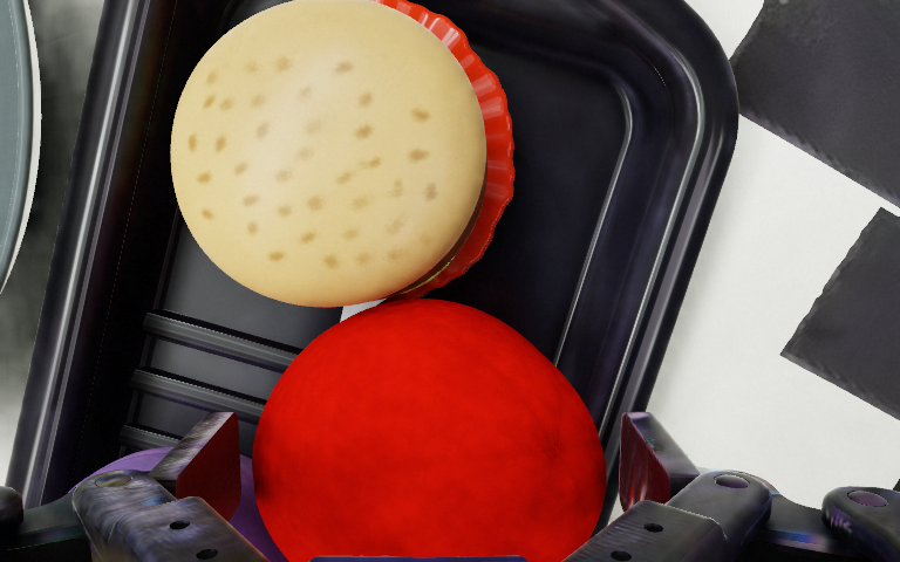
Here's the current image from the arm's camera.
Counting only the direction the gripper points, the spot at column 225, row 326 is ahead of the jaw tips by 4.1 cm.
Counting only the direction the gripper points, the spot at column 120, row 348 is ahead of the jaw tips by 3.1 cm.
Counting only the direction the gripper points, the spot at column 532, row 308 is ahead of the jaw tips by 4.1 cm.
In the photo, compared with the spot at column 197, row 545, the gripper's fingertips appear higher.
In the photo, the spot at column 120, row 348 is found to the left of the gripper.
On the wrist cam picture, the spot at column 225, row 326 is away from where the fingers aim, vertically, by 1.8 cm up.
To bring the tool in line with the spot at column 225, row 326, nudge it left.
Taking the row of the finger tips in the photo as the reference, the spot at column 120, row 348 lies above it.
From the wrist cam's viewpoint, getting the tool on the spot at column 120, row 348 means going up.
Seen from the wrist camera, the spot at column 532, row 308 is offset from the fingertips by 2.8 cm to the right.
